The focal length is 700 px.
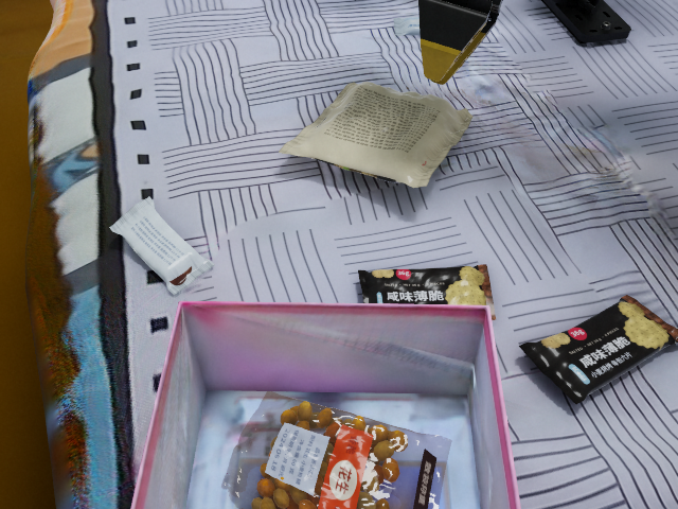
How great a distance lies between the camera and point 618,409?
1.777ft

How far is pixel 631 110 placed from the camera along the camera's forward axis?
2.650 feet

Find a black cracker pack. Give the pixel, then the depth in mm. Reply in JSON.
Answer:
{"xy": [568, 352], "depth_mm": 555}

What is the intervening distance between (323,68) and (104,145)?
270mm

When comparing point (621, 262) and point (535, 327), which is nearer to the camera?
point (535, 327)

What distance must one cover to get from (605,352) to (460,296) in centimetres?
12.3

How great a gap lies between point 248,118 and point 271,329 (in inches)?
14.42

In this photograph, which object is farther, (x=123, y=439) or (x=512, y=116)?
(x=512, y=116)

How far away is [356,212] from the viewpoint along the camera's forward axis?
69.0 centimetres

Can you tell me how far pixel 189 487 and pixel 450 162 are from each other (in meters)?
0.42

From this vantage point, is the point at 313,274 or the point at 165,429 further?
the point at 313,274

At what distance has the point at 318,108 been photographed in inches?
31.04

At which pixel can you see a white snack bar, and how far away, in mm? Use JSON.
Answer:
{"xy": [161, 250], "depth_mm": 626}

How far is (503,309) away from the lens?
60.7 centimetres

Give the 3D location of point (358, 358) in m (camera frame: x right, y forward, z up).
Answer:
(0.014, 0.502, -0.074)

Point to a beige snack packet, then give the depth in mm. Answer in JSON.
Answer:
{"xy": [410, 129], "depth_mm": 706}

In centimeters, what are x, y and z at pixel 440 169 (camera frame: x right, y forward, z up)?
(10.5, 73.2, 8.9)

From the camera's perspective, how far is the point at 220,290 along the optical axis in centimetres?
61.5

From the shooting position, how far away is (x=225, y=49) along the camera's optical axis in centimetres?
86.6

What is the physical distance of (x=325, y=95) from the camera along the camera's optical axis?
80.5 centimetres
